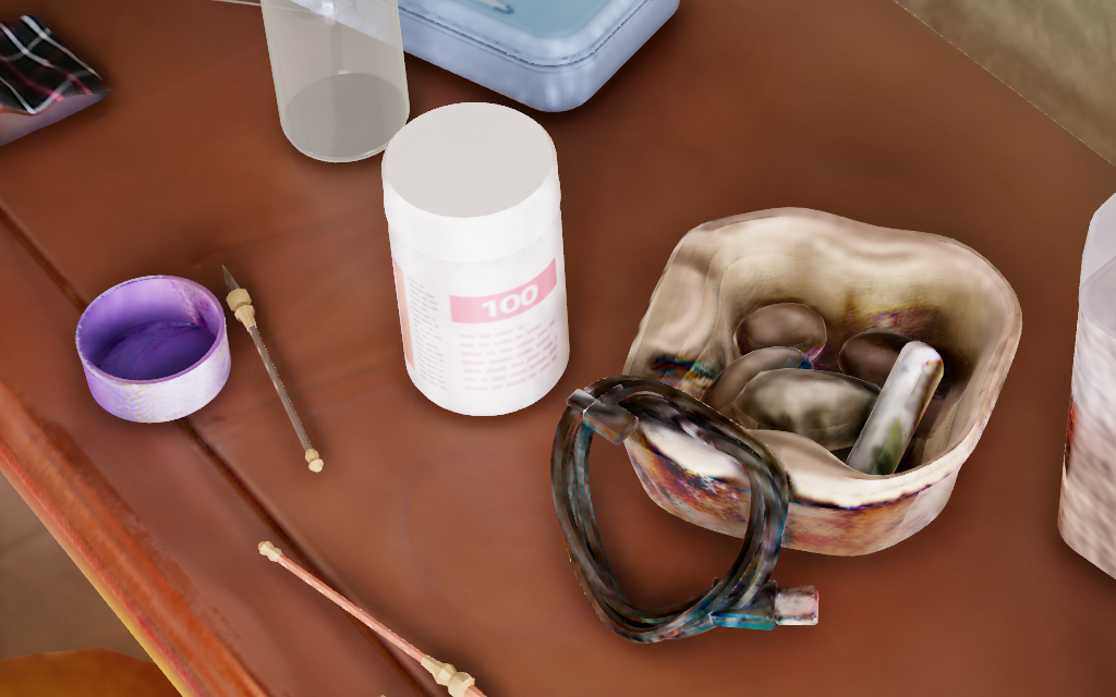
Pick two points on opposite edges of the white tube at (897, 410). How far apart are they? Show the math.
Physical span ≈ 1.4 cm
Edge pixels: (877, 400), (919, 421)
Span in the image = √((919 - 877)² + (421 - 400)²) = 47 px
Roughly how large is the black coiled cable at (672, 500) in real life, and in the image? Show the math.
Physical span ≈ 7.7 cm
Edge pixels: (638, 375), (709, 630)
Span in the image = √((709 - 638)² + (630 - 375)²) = 265 px
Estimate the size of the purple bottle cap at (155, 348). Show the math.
Physical span ≈ 4.7 cm
Edge pixels: (82, 366), (226, 331)
Span in the image = √((226 - 82)² + (366 - 331)²) = 148 px
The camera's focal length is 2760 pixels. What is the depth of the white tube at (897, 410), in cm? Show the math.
Distance = focal length × physical span / span in the image = 2760 × 1.4 / 47 = 82.2 cm
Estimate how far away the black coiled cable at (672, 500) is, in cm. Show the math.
Distance = focal length × physical span / span in the image = 2760 × 7.7 / 265 = 80.2 cm
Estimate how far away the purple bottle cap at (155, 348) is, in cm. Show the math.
Distance = focal length × physical span / span in the image = 2760 × 4.7 / 148 = 87.6 cm
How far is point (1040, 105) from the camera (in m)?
1.032
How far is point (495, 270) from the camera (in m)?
0.831
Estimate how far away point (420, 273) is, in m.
0.838
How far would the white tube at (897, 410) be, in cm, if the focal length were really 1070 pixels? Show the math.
Distance = focal length × physical span / span in the image = 1070 × 1.4 / 47 = 31.9 cm
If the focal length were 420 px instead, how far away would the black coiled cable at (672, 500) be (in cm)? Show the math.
Distance = focal length × physical span / span in the image = 420 × 7.7 / 265 = 12.2 cm
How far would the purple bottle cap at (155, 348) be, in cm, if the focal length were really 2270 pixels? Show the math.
Distance = focal length × physical span / span in the image = 2270 × 4.7 / 148 = 72.1 cm
